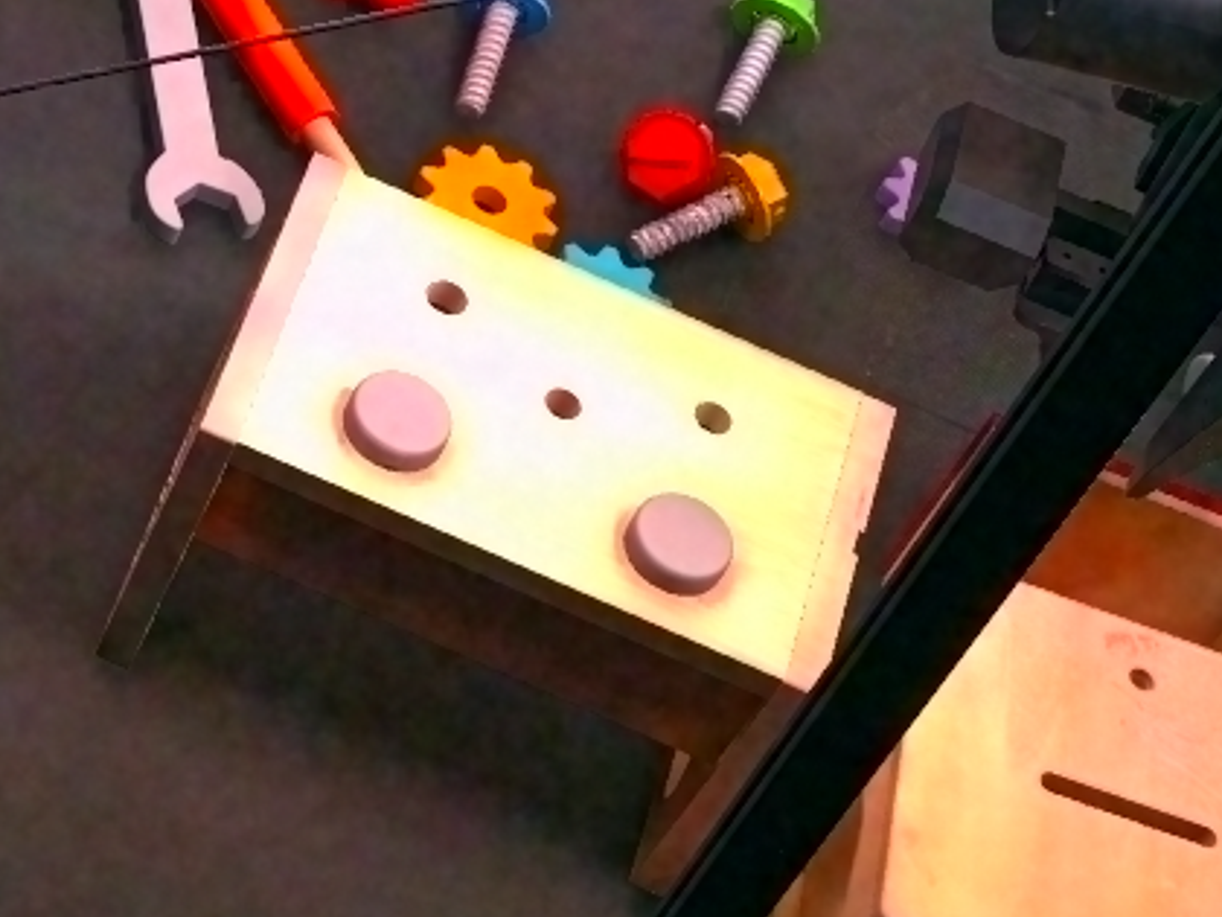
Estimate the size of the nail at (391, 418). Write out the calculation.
True size: about 3.3 cm
Edge pixels: (349, 397), (444, 445)
Size in the image = sqrt((444 - 349)^2 + (445 - 397)^2) = 106 px
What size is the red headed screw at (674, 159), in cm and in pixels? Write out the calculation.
True size: about 3.5 cm
Edge pixels: (622, 142), (712, 172)
Size in the image = sqrt((712 - 622)^2 + (172 - 142)^2) = 95 px
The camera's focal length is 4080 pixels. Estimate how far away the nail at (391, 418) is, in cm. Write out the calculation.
Distance from the camera = focal length * true size / size in the image = 4080 * 3.3 / 106 = 127.0 cm
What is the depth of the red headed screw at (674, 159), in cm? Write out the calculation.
Distance from the camera = focal length * true size / size in the image = 4080 * 3.5 / 95 = 150.3 cm
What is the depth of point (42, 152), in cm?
146.7
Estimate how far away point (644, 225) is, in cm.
152.5
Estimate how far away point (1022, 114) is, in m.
1.617
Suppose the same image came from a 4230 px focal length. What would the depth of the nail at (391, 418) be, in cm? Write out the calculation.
Distance from the camera = focal length * true size / size in the image = 4230 * 3.3 / 106 = 131.7 cm
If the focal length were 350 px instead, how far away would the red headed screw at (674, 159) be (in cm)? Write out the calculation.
Distance from the camera = focal length * true size / size in the image = 350 * 3.5 / 95 = 12.9 cm
